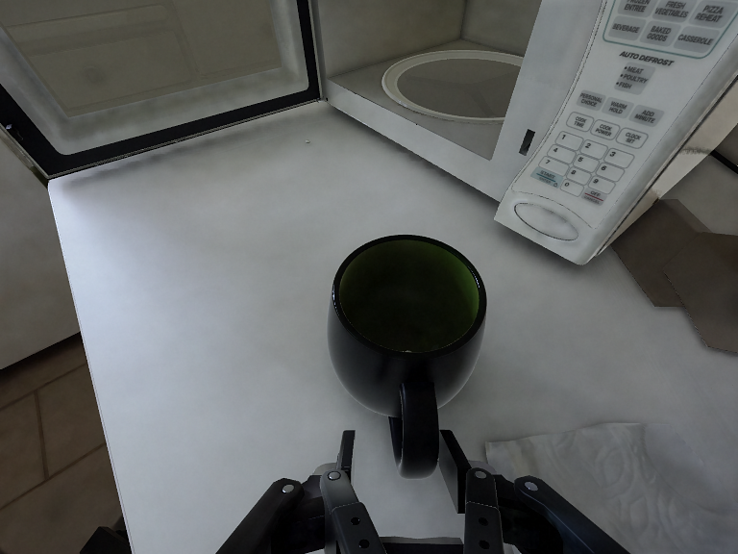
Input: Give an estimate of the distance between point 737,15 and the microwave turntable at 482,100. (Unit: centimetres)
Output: 33.6
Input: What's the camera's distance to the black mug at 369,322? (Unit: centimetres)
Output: 26.5
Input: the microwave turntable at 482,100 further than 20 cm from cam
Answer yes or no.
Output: yes
